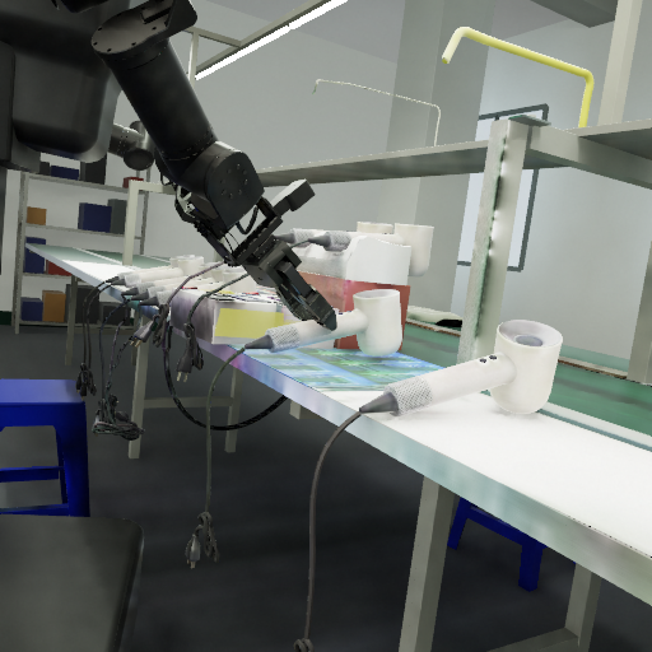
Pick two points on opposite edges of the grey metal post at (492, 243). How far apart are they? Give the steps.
True size ≈ 5.7 cm
Endpoints: (474, 240), (510, 246)
Size in the image = √((510 − 474)² + (246 − 240)²) = 36 px
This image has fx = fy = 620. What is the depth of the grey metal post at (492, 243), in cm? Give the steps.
Depth = focal length × true size / size in the image = 620 × 5.7 / 36 = 98.2 cm
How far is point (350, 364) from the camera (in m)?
1.018
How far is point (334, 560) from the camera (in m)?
2.071
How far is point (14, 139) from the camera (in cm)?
102.8
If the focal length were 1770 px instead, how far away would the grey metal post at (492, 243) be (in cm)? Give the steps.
Depth = focal length × true size / size in the image = 1770 × 5.7 / 36 = 280.2 cm
